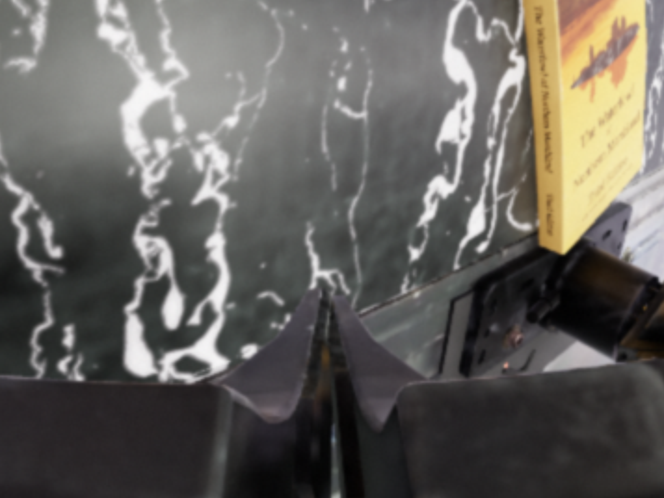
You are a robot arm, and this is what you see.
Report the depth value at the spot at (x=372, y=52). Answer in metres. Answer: Around 0.205 metres.
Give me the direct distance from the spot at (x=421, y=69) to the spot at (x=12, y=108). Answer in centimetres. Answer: Around 15.3 centimetres.
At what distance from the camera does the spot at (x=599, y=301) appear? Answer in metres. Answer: Around 0.338 metres.
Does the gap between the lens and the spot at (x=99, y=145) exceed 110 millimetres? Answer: Yes.
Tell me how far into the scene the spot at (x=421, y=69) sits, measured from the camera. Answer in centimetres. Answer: Around 22.5 centimetres.
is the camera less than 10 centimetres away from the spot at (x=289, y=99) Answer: No.
